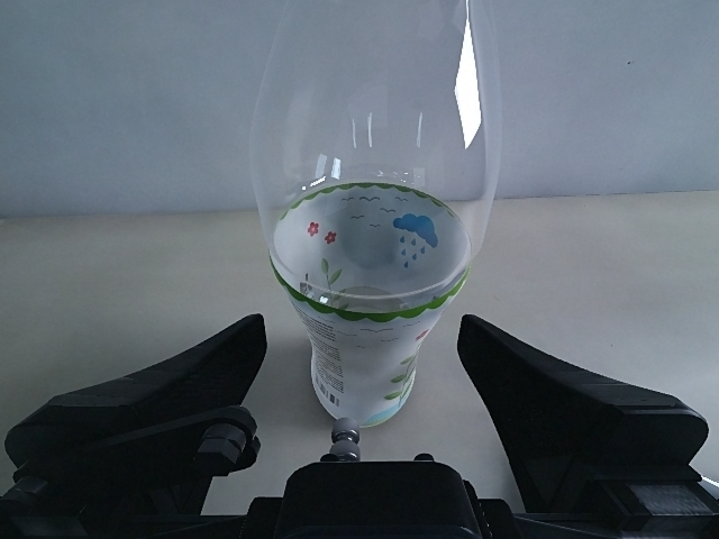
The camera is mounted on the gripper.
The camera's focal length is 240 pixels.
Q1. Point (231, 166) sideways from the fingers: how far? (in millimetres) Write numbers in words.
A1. Left: one hundred fifty-six millimetres.

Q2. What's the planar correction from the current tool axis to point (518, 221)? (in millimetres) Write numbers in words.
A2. Right: two hundred nineteen millimetres, up: fourteen millimetres.

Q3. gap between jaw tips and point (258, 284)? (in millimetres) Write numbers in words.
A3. One hundred sixty-four millimetres.

